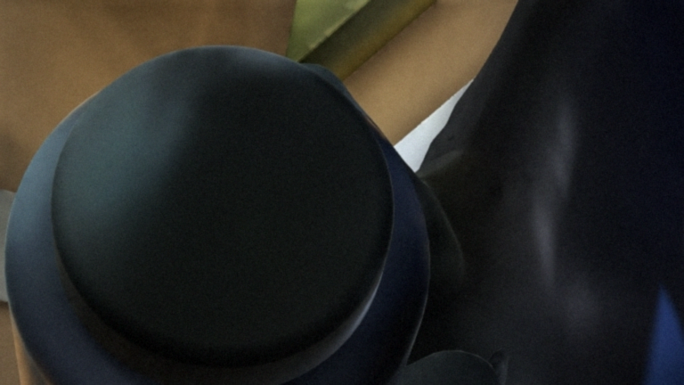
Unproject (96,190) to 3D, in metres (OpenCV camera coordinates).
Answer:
(-0.047, 0.000, 0.478)

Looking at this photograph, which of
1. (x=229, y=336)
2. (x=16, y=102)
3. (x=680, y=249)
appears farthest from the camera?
(x=16, y=102)

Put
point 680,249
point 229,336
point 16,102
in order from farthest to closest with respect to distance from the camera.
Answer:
point 16,102
point 680,249
point 229,336

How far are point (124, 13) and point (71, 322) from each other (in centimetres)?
21.3

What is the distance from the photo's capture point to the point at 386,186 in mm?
484

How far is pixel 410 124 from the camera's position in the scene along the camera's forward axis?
2.258 feet

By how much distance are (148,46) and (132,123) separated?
0.209 m

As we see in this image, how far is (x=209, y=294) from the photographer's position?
0.473m

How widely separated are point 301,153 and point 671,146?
0.609 feet

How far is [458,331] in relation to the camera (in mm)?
641

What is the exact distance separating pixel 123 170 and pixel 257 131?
27mm

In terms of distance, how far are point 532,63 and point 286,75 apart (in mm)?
173

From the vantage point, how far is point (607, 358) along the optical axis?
637 mm

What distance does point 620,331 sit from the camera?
2.089ft

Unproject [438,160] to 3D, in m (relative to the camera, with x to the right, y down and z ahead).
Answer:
(0.025, -0.008, 0.662)

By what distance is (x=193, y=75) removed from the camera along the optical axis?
488 mm

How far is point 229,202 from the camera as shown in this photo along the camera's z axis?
479mm

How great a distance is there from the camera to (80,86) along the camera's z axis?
685 millimetres

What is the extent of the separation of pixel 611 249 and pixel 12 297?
7.62 inches

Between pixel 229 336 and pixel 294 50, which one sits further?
pixel 294 50

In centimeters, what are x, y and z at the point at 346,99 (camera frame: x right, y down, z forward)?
(0.1, -1.8, 49.1)

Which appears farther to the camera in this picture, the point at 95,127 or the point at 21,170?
the point at 21,170

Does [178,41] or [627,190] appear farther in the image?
[178,41]
